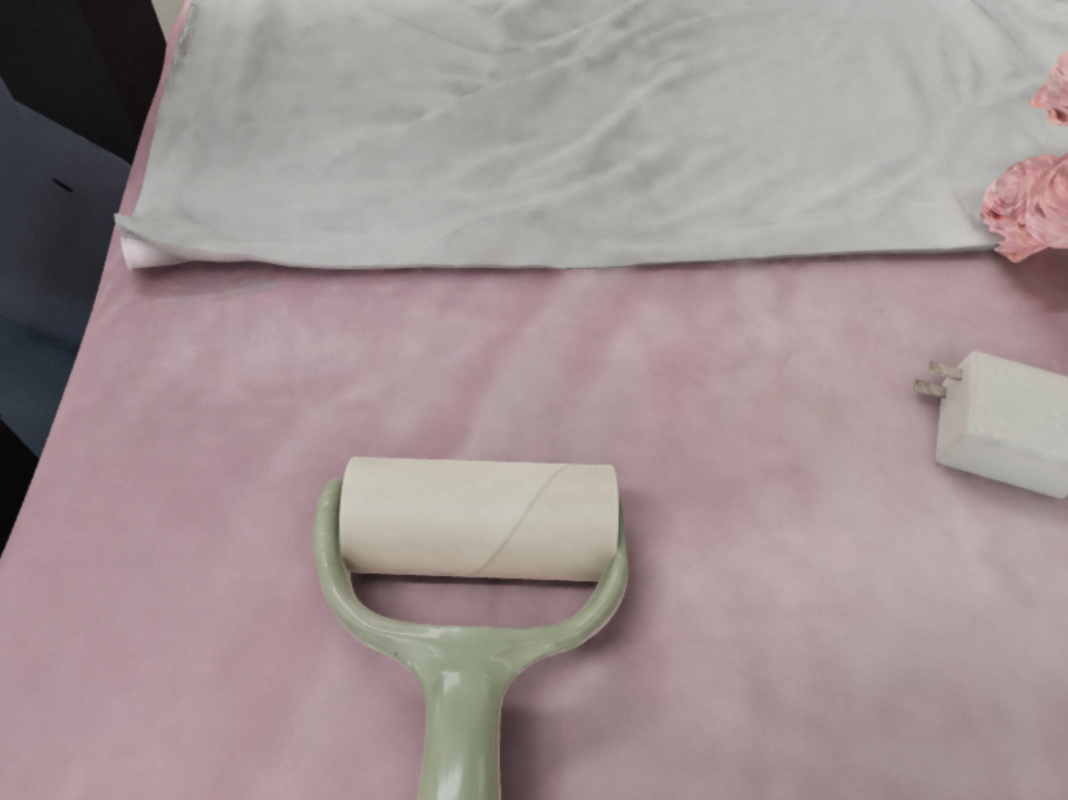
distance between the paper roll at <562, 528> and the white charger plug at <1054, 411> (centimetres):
21.6
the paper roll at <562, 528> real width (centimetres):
4.3
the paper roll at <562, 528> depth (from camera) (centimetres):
26.4
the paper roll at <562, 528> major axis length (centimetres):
9.8
